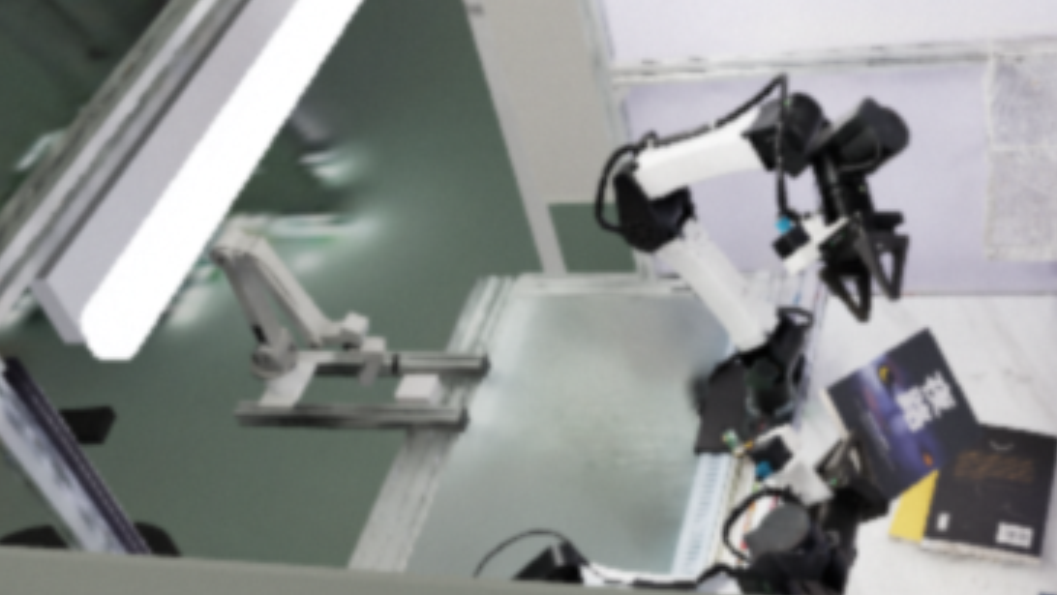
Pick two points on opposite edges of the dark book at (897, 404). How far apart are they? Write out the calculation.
True span ≈ 14.6 cm
Edges: (870, 360), (937, 470)
Span in pixels = √((937 − 870)² + (470 − 360)²) = 129 px
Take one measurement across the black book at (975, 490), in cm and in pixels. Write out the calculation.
True span ≈ 14.4 cm
Edges: (935, 483), (1050, 503)
Span in pixels = √((1050 − 935)² + (503 − 483)²) = 117 px
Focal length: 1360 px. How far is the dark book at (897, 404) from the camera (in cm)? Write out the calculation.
Distance from the camera = focal length × true span ÷ span in pixels = 1360 × 14.6 ÷ 129 = 153.9 cm
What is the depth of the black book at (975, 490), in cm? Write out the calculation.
Distance from the camera = focal length × true span ÷ span in pixels = 1360 × 14.4 ÷ 117 = 167.4 cm
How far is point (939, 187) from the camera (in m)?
1.996
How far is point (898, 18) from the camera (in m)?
1.809
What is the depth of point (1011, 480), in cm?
176.5
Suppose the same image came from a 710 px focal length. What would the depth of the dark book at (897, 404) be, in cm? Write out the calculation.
Distance from the camera = focal length × true span ÷ span in pixels = 710 × 14.6 ÷ 129 = 80.4 cm
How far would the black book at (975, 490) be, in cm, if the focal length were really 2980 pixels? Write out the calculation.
Distance from the camera = focal length × true span ÷ span in pixels = 2980 × 14.4 ÷ 117 = 366.8 cm
